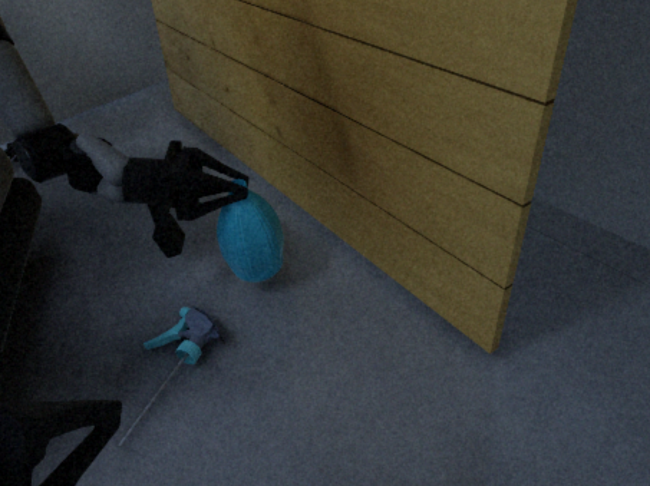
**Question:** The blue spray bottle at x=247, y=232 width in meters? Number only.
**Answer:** 0.089

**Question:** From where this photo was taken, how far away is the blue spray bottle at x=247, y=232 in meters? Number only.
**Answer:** 0.658

